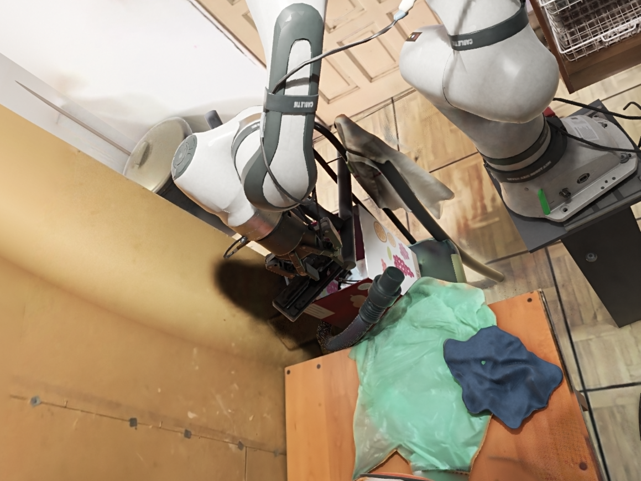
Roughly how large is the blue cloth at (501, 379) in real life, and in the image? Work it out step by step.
True size ≈ 19.1 cm
Edge pixels: (445, 339), (541, 408)
Size in pixels = √((541 − 445)² + (408 − 339)²) = 118 px
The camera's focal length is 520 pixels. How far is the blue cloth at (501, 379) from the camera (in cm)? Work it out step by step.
Depth = focal length × true size ÷ size in pixels = 520 × 19.1 ÷ 118 = 84.2 cm
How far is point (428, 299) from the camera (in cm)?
104.2
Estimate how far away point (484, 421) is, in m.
0.886
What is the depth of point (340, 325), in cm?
129.3
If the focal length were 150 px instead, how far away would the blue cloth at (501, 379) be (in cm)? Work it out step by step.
Depth = focal length × true size ÷ size in pixels = 150 × 19.1 ÷ 118 = 24.3 cm
